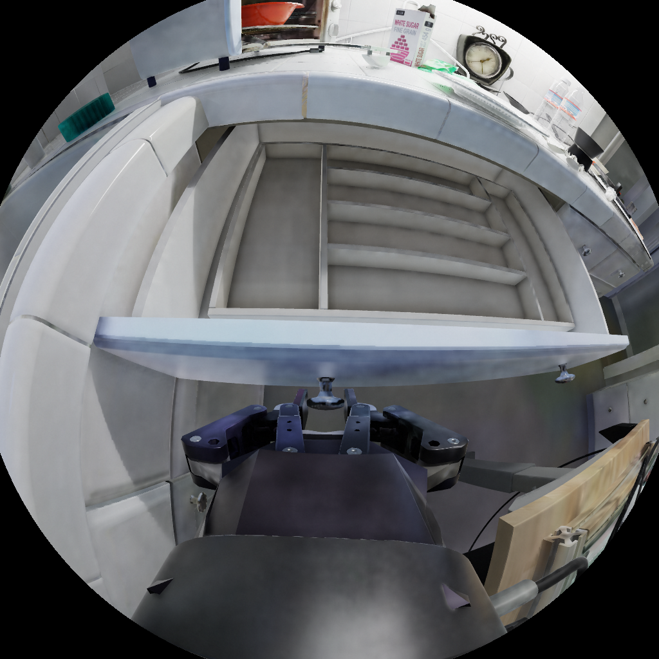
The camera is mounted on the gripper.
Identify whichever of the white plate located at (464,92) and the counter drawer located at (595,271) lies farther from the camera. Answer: the counter drawer
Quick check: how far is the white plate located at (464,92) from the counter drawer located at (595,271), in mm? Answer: 697 millimeters
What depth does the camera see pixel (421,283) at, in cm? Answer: 27.9 centimeters
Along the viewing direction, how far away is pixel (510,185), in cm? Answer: 37.3 centimeters
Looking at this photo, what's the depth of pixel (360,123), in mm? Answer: 235 millimeters
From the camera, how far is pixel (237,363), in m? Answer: 0.134 meters
